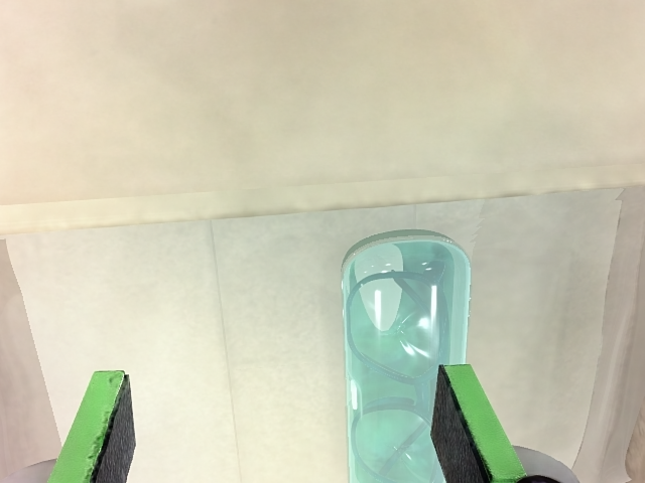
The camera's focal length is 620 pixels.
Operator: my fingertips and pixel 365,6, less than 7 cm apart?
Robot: No
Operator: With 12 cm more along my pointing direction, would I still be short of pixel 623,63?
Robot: No
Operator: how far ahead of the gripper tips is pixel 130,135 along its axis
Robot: About 6.1 cm
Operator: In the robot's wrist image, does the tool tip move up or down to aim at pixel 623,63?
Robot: Up
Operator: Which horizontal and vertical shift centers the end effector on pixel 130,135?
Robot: 4.4 cm left, 5.1 cm up
